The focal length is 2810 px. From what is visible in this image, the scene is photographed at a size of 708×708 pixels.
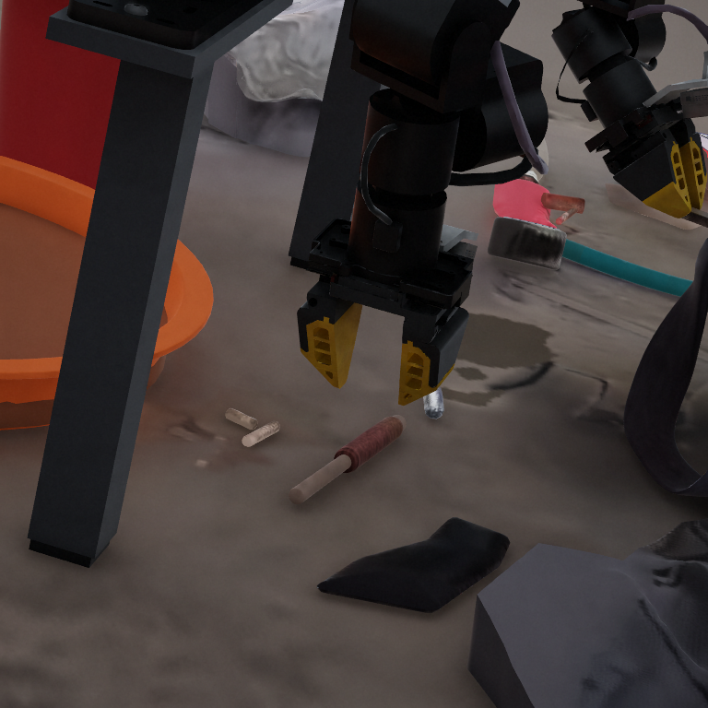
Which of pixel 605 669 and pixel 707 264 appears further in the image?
pixel 707 264

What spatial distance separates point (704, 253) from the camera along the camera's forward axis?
79.21 inches

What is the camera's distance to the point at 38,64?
7.264 feet

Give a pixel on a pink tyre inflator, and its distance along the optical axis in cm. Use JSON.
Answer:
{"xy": [520, 208], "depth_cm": 240.4}

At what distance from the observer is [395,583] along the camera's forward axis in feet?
5.523

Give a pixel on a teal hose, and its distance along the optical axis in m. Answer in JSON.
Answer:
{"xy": [638, 277], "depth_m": 2.356}

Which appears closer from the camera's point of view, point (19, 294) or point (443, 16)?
point (443, 16)

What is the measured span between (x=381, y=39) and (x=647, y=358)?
0.462 metres

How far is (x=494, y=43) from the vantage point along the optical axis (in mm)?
1704

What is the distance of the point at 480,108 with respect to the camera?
1743 mm

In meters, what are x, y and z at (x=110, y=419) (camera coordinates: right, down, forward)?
(-0.139, 0.038, 1.603)

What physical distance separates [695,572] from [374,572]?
194 millimetres

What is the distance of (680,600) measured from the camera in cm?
166.8

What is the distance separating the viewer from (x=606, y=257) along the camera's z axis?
2367 mm

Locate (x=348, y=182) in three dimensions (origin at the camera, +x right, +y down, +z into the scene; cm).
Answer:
(-0.5, -13.3, 218.3)

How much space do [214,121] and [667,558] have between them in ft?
3.015

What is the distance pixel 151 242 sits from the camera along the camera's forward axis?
1565 mm

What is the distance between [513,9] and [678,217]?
81.9 centimetres

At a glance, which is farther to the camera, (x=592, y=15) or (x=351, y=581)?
(x=592, y=15)
